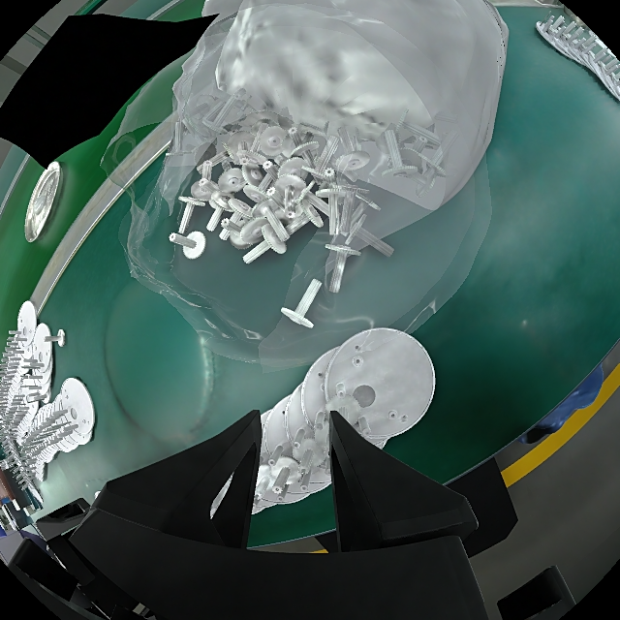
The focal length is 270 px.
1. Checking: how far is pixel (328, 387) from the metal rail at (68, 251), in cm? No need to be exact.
Roughly 32 centimetres.
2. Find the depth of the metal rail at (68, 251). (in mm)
Roughly 227 millimetres.
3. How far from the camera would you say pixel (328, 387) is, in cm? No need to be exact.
Roughly 15 centimetres.
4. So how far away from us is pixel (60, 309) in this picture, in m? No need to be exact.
Roughly 0.23 metres.
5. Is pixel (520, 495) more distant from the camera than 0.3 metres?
Yes.
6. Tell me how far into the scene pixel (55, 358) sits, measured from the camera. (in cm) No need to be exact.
Roughly 23 centimetres.
